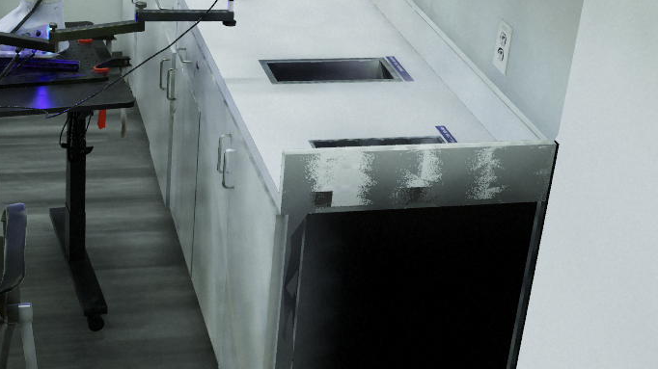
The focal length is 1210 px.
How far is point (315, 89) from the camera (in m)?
3.06
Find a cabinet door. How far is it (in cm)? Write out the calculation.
Position in the image: (181, 211)
Edges: (182, 68), (188, 271)
Size in pixels = √((188 - 182)² + (271 - 68)²) = 203 px
Actual size ≈ 61.6 cm
Distance from the camera = focal length × actual size / size in pixels = 1210 × 61.6 / 203 = 367.2 cm
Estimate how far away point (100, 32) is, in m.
2.96
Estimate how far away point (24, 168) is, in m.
4.39
